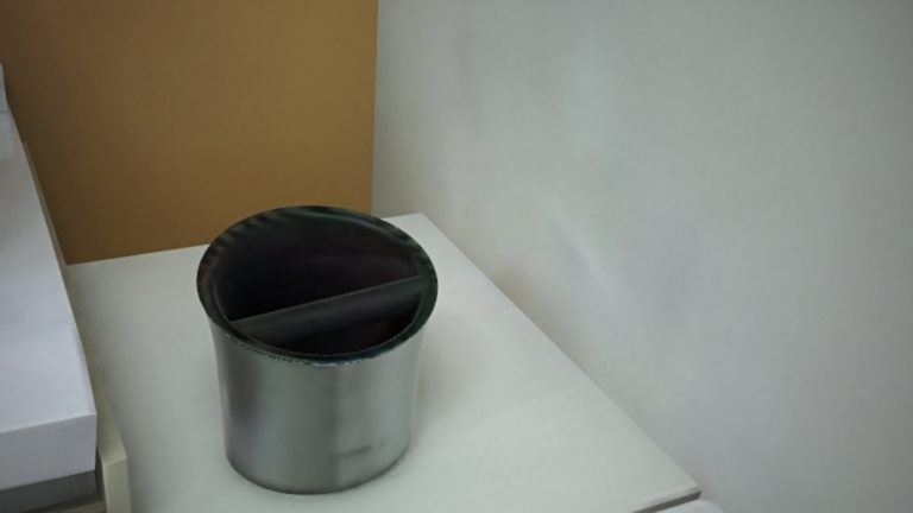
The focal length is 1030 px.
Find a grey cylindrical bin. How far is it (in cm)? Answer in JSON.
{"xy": [295, 432], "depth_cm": 78.1}
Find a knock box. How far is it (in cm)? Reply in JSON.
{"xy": [326, 315], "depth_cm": 78.2}
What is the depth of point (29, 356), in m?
0.73
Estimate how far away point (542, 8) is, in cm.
96.5
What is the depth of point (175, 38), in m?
1.22
